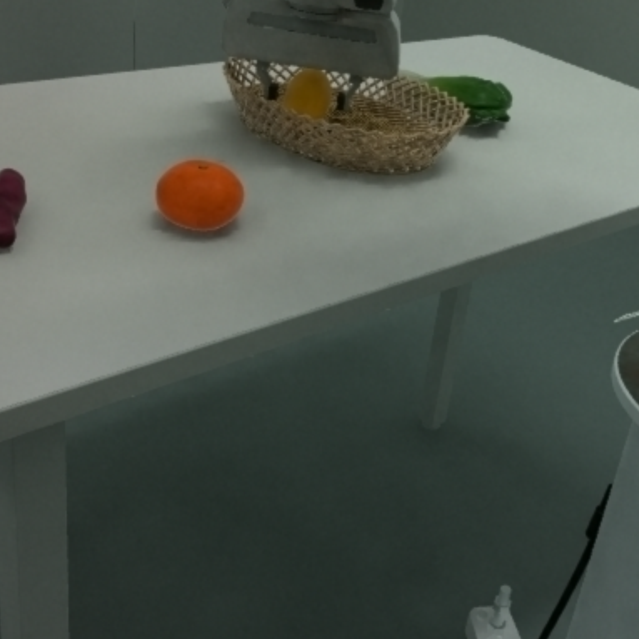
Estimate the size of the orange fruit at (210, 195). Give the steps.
Real span: about 7.7 cm
Opposite edges: (155, 195), (244, 195)
Apparent span = 244 - 155 = 89 px
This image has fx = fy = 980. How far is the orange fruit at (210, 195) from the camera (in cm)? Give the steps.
Distance from the camera = focal length * real span / apparent span = 980 * 7.7 / 89 = 84.8 cm
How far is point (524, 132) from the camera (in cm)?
127.1
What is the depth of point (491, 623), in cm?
136.4
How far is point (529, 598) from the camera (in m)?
1.580
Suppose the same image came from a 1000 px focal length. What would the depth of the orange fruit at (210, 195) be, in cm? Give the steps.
Distance from the camera = focal length * real span / apparent span = 1000 * 7.7 / 89 = 86.5 cm
